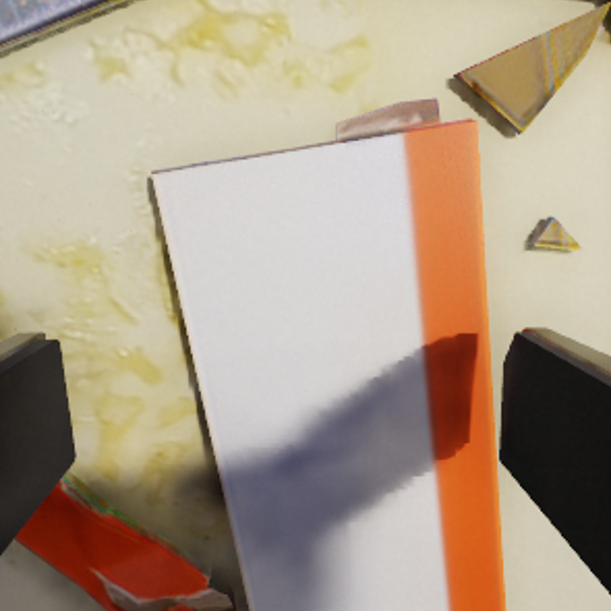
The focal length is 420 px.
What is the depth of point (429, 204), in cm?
7.7
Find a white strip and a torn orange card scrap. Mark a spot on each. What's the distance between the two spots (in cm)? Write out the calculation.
White strip: pixel (386, 332), depth ≈ 8.2 cm
Torn orange card scrap: pixel (129, 589), depth ≈ 9.5 cm
Offset in the image plane ≈ 8.1 cm
Depth offset = 9.5 − 8.2 = 1.3 cm
Total distance = √(offset in the image plane² + depth offset²) = √(8.1² + 1.3²) = 8.2 cm
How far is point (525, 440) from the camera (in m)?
0.066
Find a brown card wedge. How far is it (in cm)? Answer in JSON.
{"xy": [539, 71], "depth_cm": 7.3}
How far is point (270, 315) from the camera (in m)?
0.080
